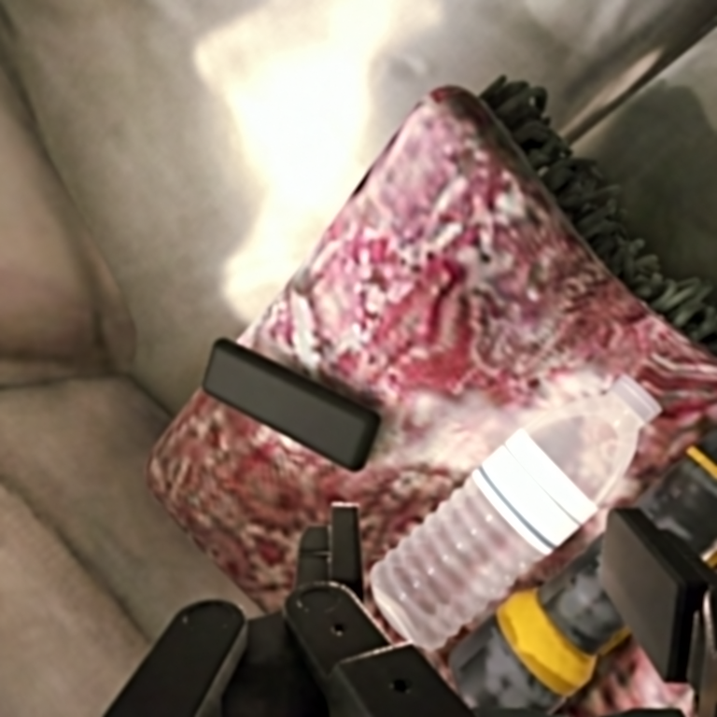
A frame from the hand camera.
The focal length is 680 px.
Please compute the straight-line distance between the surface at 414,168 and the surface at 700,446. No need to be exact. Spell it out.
Twenty-two centimetres.

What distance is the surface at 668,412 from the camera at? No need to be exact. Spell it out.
Forty centimetres.

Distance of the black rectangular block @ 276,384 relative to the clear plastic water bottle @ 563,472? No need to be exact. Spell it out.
Seventeen centimetres.

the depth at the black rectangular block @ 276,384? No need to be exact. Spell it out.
Forty-one centimetres.

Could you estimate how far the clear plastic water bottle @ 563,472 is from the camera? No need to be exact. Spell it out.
Thirty-seven centimetres.

